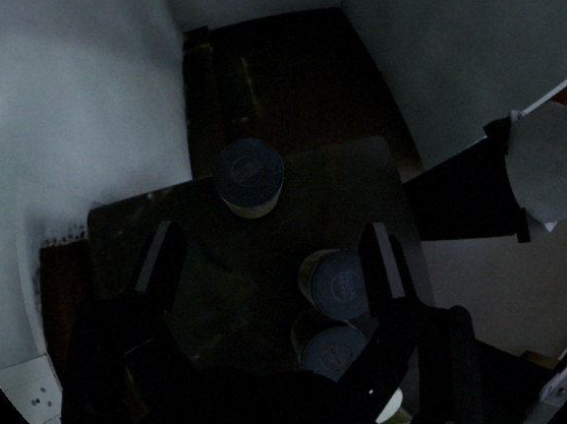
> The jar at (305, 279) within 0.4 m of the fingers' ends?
Yes
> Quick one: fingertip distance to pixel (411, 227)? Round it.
About 0.39 m
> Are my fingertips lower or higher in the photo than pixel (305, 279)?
Higher
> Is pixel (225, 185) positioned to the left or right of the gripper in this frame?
Left
